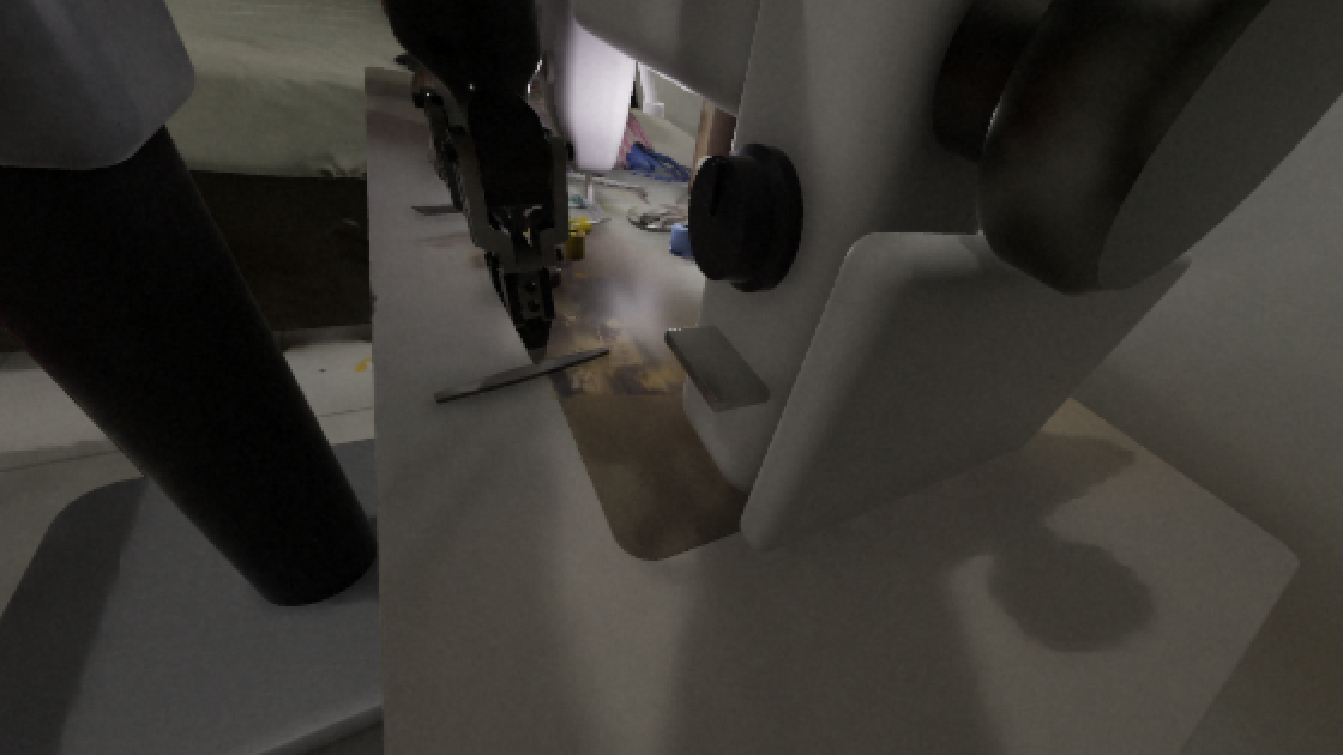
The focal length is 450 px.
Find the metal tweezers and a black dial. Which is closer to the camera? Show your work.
Metal tweezers: pixel (497, 382), depth ≈ 25.3 cm
Black dial: pixel (754, 207), depth ≈ 14.6 cm
Depths: 14.6 < 25.3
Closer: black dial
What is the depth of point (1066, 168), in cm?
8.2
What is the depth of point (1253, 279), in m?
0.344
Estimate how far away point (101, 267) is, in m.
0.303
